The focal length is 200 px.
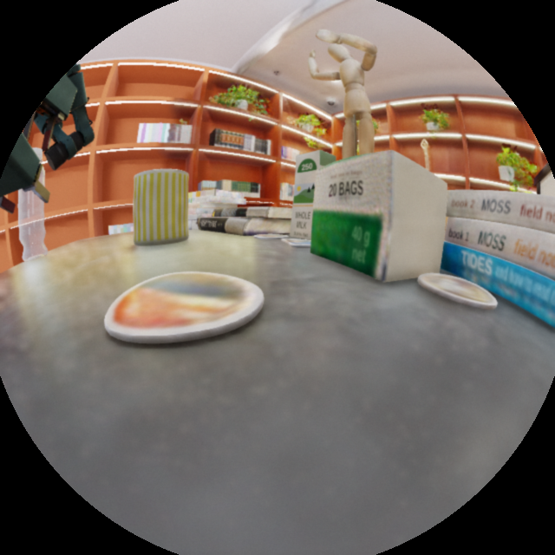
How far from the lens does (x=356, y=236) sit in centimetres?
12.1

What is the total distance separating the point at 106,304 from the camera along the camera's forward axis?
0.204ft

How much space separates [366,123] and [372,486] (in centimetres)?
27.9

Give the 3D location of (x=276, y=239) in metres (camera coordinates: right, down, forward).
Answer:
(-0.002, -0.051, 0.272)

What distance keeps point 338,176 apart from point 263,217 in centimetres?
20.3

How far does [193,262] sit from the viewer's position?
0.135 meters

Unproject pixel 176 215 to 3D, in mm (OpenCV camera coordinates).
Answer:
(-124, -76, 220)

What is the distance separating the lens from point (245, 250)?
18.5 centimetres

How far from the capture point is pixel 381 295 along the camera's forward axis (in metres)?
0.085

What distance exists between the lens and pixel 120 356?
0.123 feet

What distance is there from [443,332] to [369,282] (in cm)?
5.5

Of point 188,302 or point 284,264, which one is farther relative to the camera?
point 284,264

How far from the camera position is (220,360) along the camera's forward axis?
0.043 m

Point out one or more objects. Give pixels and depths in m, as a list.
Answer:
- white book (481, 239): 0.093 m
- yellow striped mug (157, 199): 0.197 m

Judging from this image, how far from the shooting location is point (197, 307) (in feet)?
0.201

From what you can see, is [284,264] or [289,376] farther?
[284,264]

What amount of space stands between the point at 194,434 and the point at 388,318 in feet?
0.220

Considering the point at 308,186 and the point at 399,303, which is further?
the point at 308,186
